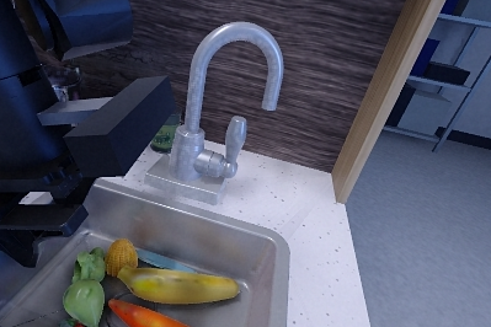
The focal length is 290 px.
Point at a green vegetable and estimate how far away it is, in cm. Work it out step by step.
Location: (87, 300)
Opposite edges: (62, 298), (103, 307)
Size in pixels = sqrt((103 - 62)**2 + (307 - 298)**2) = 42 px
Real size ~ 3.6 cm
Distance = focal length * real size / size in pixels = 290 * 3.6 / 42 = 24.9 cm
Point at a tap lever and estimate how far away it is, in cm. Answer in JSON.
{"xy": [235, 124], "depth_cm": 30.3}
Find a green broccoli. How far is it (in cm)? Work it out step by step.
Location: (94, 258)
Opposite edges: (75, 265), (105, 264)
Size in pixels = sqrt((105 - 75)**2 + (265 - 264)**2) = 30 px
Real size ~ 3.0 cm
Distance = focal length * real size / size in pixels = 290 * 3.0 / 30 = 29.0 cm
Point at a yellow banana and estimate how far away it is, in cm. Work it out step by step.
Location: (201, 289)
Opposite edges: (123, 281), (237, 294)
Size in pixels = sqrt((237 - 123)**2 + (294 - 281)**2) = 115 px
Real size ~ 11.8 cm
Distance = focal length * real size / size in pixels = 290 * 11.8 / 115 = 29.8 cm
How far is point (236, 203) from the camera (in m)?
0.347
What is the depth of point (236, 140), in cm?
30.9
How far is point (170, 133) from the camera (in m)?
0.404
